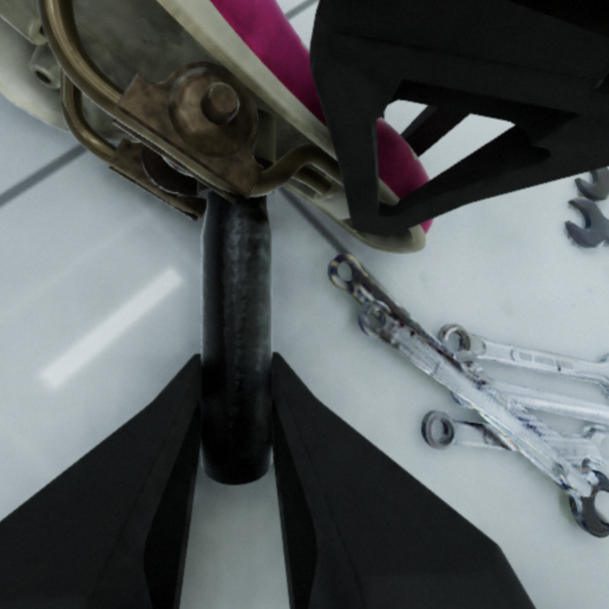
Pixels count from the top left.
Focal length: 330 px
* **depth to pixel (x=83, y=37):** 88 millimetres.
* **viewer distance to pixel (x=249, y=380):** 96 millimetres.
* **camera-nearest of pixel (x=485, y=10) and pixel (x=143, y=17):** Pixel (x=485, y=10).
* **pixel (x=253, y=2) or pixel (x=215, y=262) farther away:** Pixel (x=215, y=262).
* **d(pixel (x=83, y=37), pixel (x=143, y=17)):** 29 millimetres.
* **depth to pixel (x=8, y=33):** 87 millimetres.
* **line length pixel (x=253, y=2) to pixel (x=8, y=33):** 99 millimetres.
